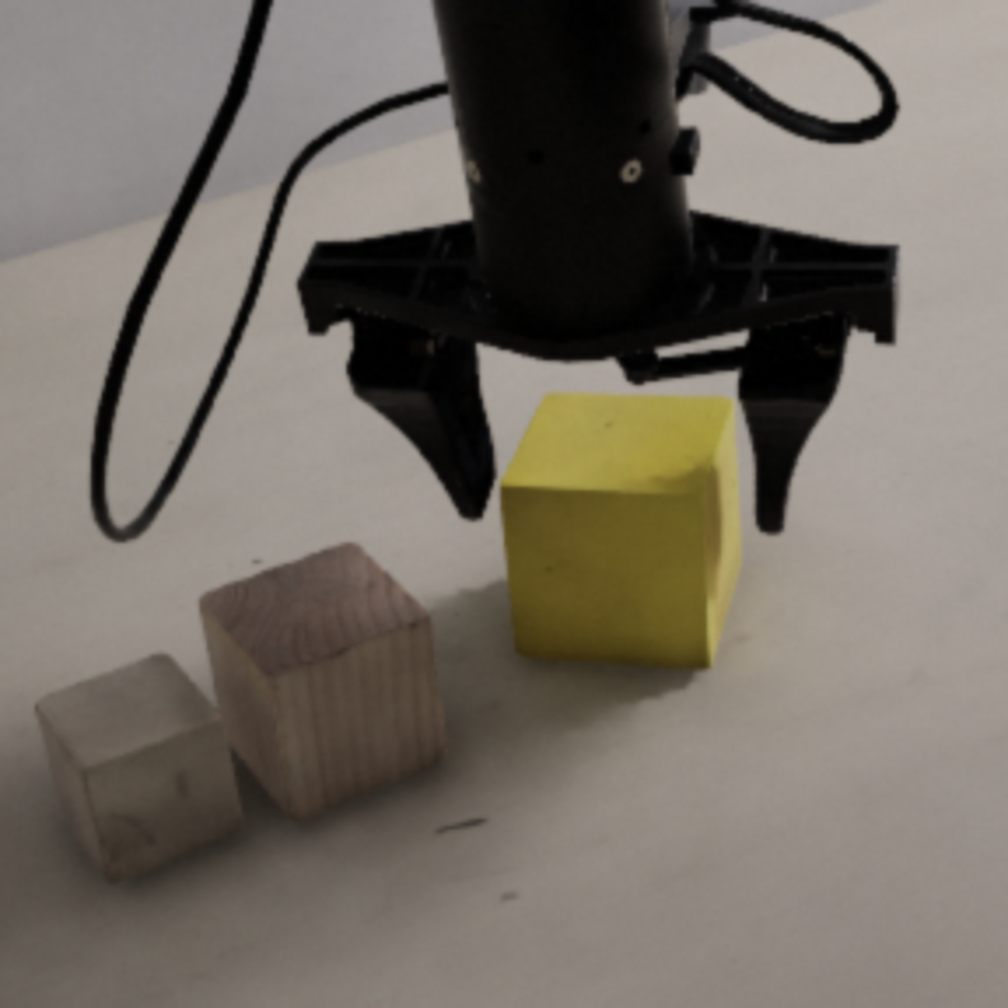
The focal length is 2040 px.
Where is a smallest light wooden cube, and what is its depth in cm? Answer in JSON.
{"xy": [138, 740], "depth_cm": 53.4}
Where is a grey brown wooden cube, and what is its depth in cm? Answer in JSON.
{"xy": [372, 712], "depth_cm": 55.6}
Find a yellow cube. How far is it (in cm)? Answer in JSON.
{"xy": [631, 495], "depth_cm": 57.7}
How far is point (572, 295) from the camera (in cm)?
52.7
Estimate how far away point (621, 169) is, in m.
0.50
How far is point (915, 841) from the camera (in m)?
0.53
